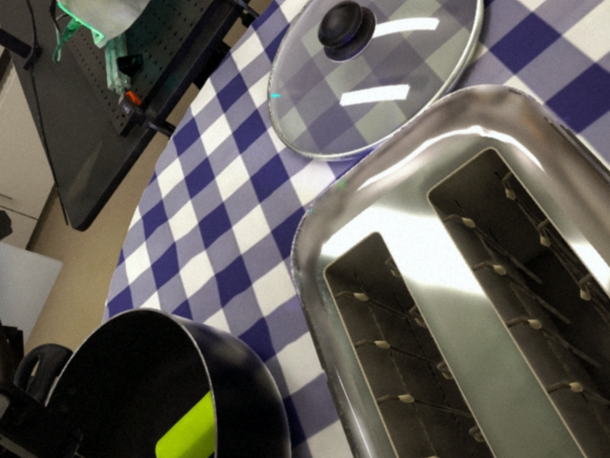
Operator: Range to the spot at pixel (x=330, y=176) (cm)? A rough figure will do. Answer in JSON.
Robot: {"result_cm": 53}
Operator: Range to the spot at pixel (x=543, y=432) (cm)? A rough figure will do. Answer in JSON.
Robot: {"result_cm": 17}
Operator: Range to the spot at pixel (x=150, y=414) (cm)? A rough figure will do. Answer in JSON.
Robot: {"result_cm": 56}
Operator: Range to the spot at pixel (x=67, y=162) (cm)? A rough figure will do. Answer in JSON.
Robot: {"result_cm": 91}
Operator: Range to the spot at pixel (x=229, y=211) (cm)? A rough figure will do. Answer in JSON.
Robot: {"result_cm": 61}
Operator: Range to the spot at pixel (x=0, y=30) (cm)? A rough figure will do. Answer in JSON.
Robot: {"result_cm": 115}
